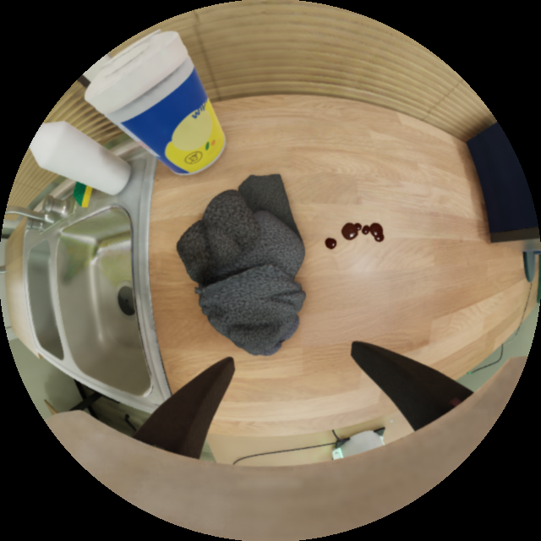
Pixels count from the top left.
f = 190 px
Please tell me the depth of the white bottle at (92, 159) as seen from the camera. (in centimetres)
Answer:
Looks like 15.2 centimetres.
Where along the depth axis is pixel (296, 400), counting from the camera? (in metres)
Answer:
Roughly 0.253 metres from the viewpoint.
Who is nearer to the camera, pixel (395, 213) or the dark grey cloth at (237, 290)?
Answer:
The dark grey cloth at (237, 290) is nearer the lens.
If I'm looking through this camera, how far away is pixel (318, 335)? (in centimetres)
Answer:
25.0 centimetres.
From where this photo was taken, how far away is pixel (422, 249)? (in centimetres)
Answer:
It's roughly 24.2 centimetres from the lens.
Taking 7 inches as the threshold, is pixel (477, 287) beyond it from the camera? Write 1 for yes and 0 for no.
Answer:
1
